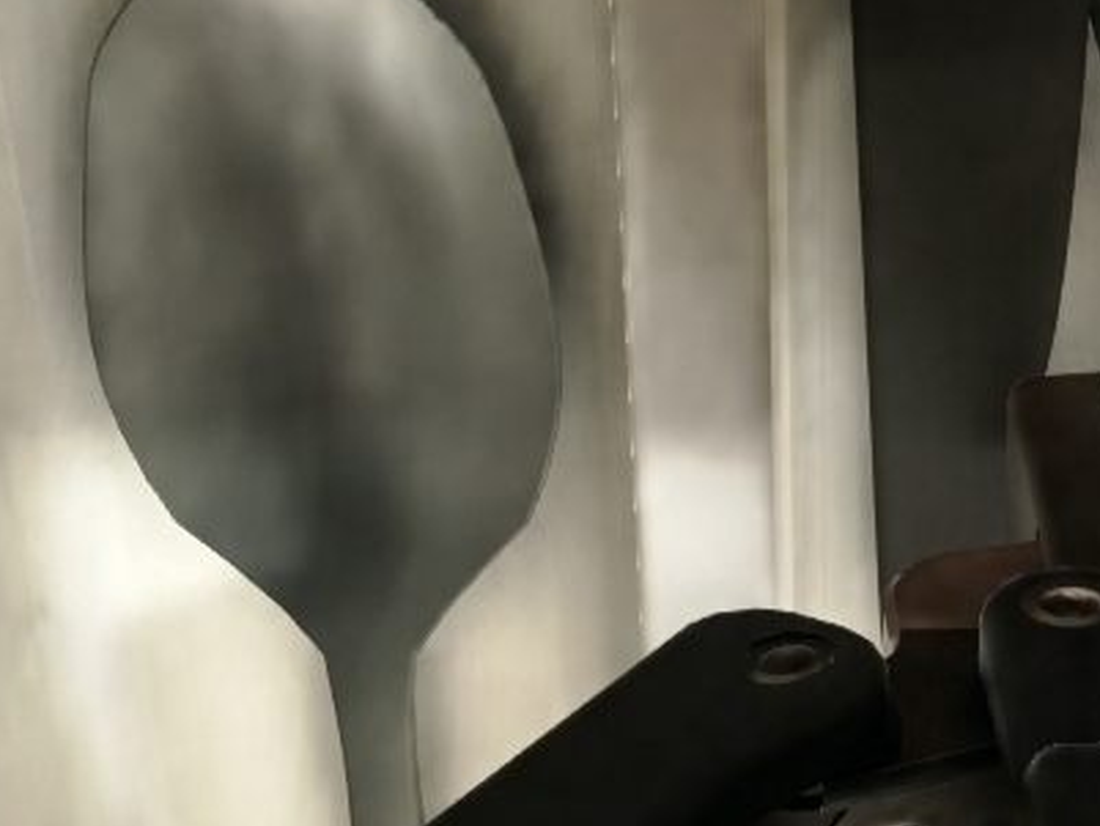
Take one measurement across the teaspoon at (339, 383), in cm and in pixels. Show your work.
Actual size: about 3.9 cm
Endpoints: (129, 449), (556, 317)
Size in pixels = sqrt((556 - 129)^2 + (449 - 317)^2) = 447 px
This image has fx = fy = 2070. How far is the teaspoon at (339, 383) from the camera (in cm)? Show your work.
Distance = focal length * actual size / size in pixels = 2070 * 3.9 / 447 = 18.1 cm
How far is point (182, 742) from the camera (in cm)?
19.5
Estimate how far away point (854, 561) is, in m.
0.188
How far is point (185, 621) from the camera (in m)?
0.190
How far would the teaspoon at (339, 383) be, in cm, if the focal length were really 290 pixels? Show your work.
Distance = focal length * actual size / size in pixels = 290 * 3.9 / 447 = 2.5 cm
